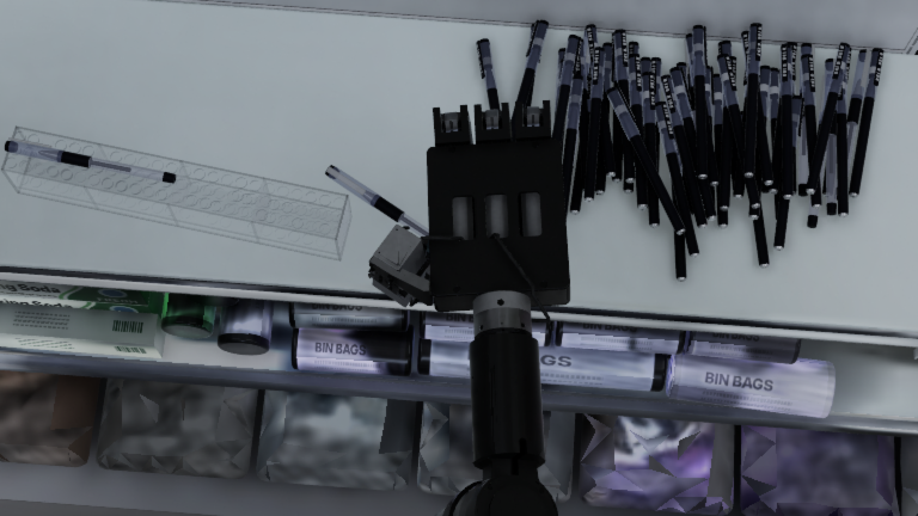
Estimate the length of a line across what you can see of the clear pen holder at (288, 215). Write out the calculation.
Actual size: about 30.7 cm
Opposite edges: (5, 156), (348, 228)
Size in pixels = sqrt((348 - 5)^2 + (228 - 156)^2) = 350 px
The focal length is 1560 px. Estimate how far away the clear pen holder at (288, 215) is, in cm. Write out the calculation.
Distance = focal length * actual size / size in pixels = 1560 * 30.7 / 350 = 136.8 cm
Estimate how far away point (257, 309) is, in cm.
158.6
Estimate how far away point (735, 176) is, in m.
1.40
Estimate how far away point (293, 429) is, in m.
1.92
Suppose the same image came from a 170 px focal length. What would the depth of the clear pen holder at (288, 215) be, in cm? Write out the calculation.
Distance = focal length * actual size / size in pixels = 170 * 30.7 / 350 = 14.9 cm
